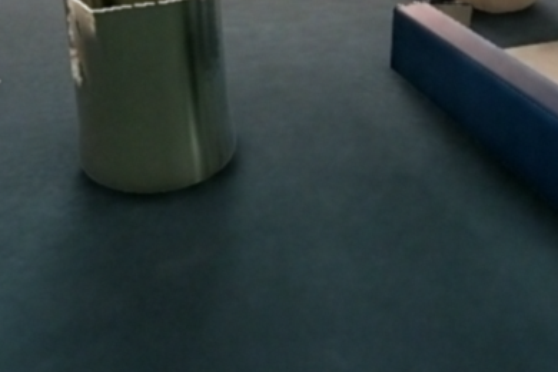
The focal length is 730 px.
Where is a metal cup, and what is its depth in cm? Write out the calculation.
Location: (133, 53)
Edge pixels: (74, 83), (225, 68)
Size in the image = √((225 − 74)² + (83 − 68)²) = 152 px
Actual size ≈ 5.8 cm
Depth = focal length × actual size ÷ size in the image = 730 × 5.8 ÷ 152 = 27.9 cm
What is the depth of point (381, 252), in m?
0.254
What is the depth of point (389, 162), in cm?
30.9
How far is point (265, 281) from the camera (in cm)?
24.1
